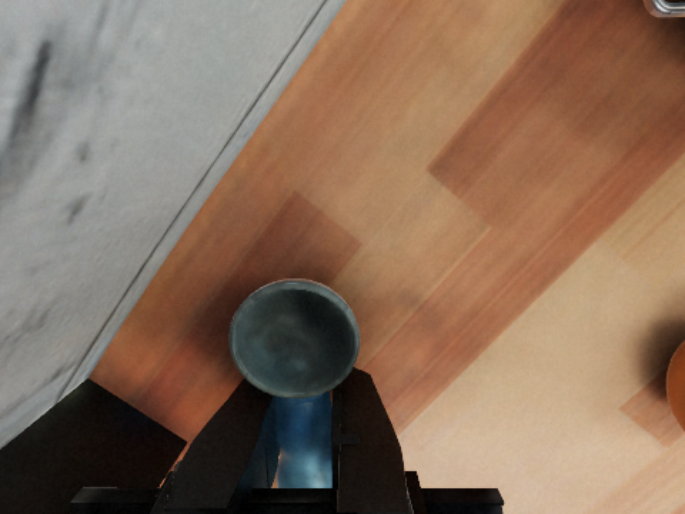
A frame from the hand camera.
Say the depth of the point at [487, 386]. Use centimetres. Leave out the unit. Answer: 12.1
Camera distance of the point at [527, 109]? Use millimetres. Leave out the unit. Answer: 96
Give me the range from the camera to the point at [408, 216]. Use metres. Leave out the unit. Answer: 0.104
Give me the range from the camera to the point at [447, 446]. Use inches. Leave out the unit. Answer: 5.0
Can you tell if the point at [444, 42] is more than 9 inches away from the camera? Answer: nope
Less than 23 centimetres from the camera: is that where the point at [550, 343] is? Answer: yep
